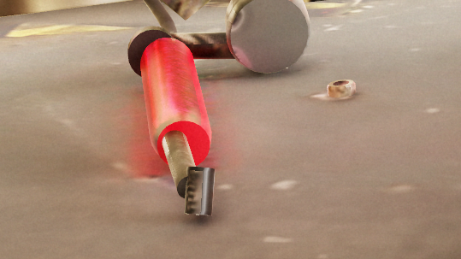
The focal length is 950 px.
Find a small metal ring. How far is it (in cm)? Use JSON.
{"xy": [336, 91], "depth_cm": 50.0}
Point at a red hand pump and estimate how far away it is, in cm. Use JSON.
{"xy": [178, 103], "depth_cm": 43.4}
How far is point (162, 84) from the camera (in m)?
0.472
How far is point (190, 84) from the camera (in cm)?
47.4
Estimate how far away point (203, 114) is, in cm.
43.7
